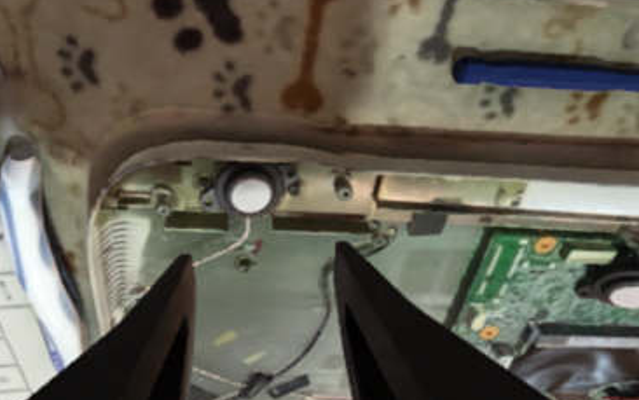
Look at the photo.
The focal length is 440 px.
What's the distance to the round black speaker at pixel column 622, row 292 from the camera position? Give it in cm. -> 17.3
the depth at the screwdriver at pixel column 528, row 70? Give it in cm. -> 13.2
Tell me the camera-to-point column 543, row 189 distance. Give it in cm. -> 15.1
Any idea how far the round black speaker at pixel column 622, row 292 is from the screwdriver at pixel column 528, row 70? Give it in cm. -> 9.1
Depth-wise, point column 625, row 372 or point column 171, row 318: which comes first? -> point column 171, row 318
